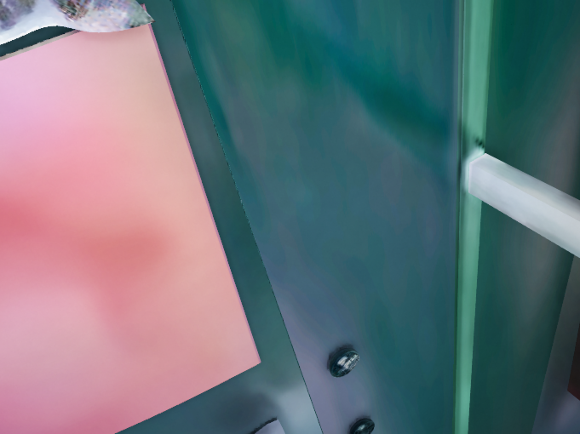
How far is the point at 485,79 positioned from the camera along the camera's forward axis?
77.4 centimetres

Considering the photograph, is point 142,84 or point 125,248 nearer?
point 142,84

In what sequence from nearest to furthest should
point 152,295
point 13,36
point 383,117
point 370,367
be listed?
point 13,36
point 152,295
point 383,117
point 370,367

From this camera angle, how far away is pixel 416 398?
1.246m

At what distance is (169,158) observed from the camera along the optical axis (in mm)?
569

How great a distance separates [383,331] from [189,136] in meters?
0.635

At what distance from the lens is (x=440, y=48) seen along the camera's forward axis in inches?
27.94

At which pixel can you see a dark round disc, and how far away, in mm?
[341, 357], 940 mm

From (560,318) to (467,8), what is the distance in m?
1.168

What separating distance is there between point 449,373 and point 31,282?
107.6 centimetres

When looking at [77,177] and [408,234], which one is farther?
[408,234]

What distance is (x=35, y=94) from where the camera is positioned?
0.466 m

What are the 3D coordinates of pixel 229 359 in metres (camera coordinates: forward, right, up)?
(0.795, -0.101, -0.239)

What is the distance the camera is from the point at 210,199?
634 mm

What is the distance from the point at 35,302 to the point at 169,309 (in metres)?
0.175

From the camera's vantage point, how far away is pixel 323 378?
3.207 ft

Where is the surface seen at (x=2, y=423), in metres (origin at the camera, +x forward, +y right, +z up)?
(0.628, -0.384, -0.276)

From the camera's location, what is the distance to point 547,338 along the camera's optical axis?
151.0 centimetres
